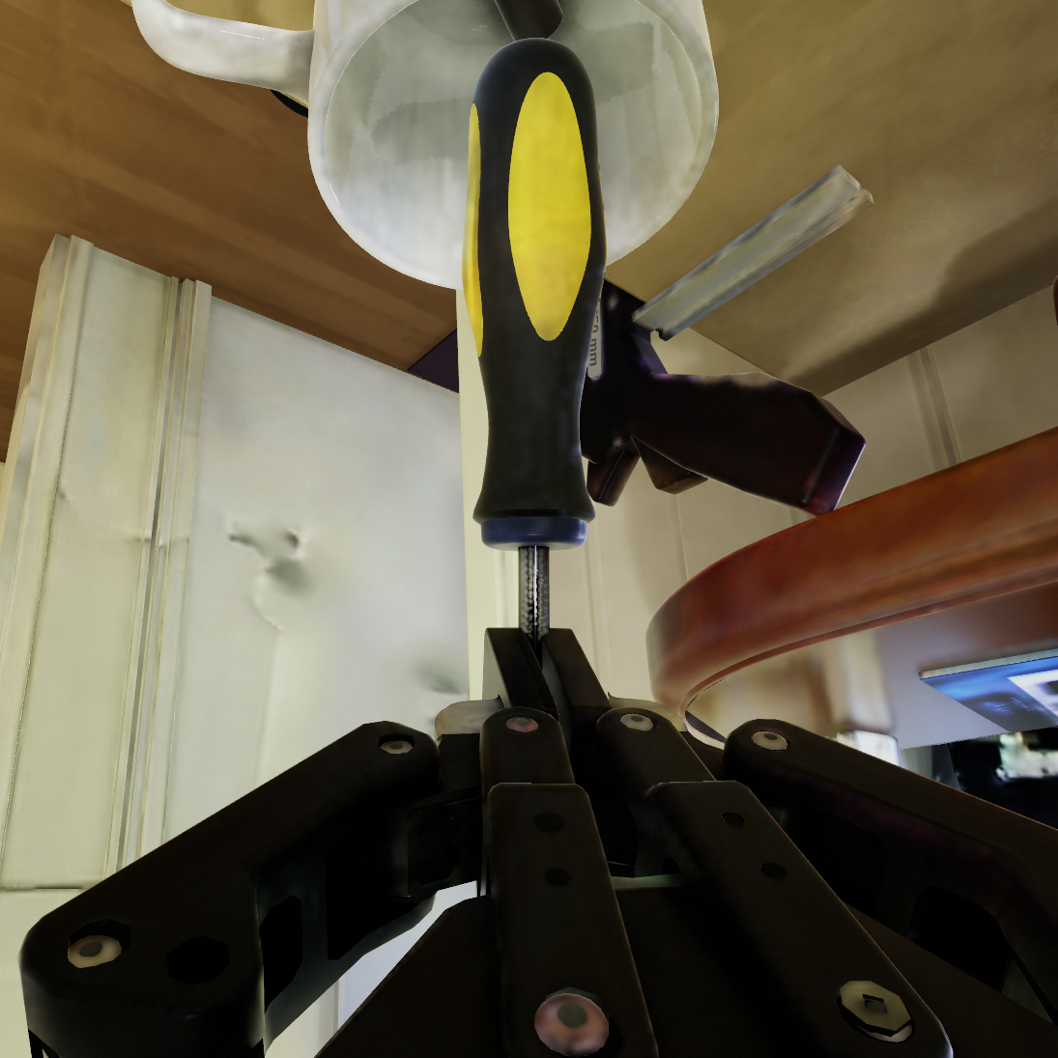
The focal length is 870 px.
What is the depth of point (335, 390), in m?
1.86
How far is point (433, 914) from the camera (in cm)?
161.3
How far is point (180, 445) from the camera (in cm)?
156.4
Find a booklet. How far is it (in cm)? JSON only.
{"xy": [1015, 690], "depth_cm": 36.4}
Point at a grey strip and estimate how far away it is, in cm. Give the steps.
Position in the image: (830, 209)
Opposite edges: (642, 327), (859, 182)
Size in pixels = √((859 − 642)² + (327 − 182)²) = 261 px
Physical size ≈ 9.8 cm
Distance from the camera = focal length × physical size / size in pixels = 870 × 9.8 / 261 = 32.7 cm
